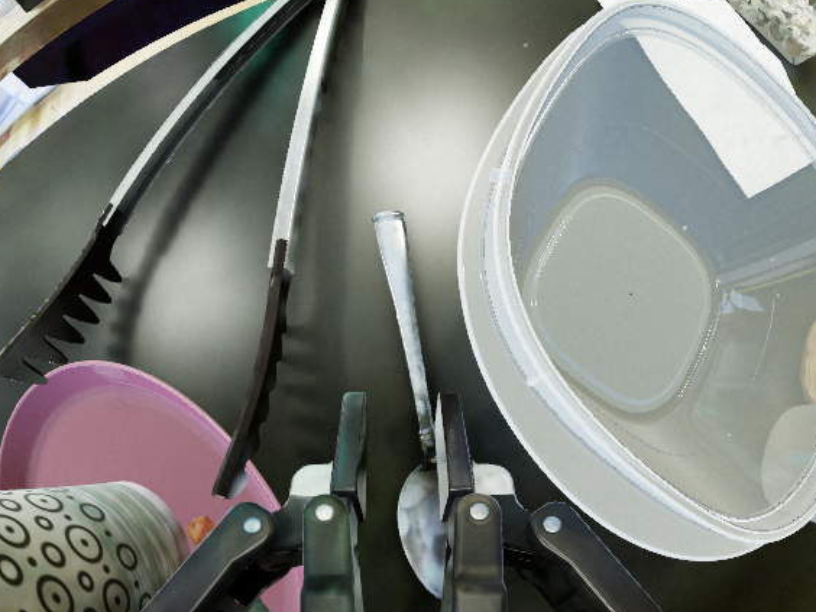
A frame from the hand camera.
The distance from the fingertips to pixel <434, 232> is 8cm.
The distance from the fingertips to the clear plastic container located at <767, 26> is 44cm.
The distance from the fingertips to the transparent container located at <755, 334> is 16cm.
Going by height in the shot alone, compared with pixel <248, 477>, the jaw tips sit higher.
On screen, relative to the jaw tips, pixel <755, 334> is higher.
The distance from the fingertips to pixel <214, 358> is 8cm.
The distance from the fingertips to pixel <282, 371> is 6cm.
